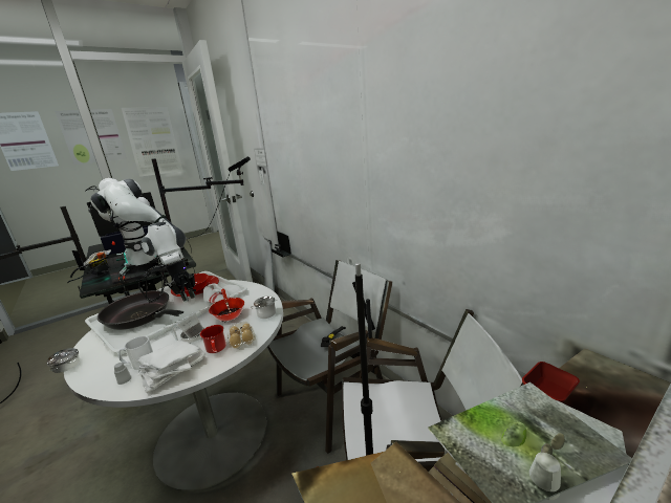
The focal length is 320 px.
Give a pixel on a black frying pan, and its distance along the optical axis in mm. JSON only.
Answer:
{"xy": [124, 318], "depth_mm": 1594}

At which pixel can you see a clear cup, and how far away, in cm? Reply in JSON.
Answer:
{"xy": [192, 325], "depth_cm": 135.8}

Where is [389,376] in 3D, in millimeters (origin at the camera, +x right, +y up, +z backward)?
(339, -786, -2029)

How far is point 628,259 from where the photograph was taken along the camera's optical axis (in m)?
0.90

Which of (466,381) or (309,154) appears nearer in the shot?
(466,381)

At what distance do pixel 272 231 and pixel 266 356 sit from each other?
1100 millimetres

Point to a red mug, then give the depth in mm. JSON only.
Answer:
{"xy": [213, 339], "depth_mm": 1262}

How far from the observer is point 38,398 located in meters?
2.14

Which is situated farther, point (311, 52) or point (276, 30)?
point (276, 30)

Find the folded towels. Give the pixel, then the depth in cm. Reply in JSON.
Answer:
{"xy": [158, 361], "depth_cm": 115.1}

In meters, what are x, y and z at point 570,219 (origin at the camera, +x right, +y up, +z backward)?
(0.719, 0.098, -0.989)

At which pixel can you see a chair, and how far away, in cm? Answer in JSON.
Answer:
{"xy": [316, 367], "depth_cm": 163.3}

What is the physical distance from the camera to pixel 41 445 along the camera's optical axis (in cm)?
179.6

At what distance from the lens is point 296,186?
2.30 meters

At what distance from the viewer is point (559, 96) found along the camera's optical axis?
0.93 meters

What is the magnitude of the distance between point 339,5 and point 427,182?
0.94m

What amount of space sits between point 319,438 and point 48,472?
4.533 ft

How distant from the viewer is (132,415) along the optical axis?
194.3 centimetres

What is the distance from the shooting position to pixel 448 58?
1.16 m

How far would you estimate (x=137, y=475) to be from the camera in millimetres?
1591

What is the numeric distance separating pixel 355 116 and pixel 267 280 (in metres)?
2.09

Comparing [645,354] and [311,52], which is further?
[311,52]
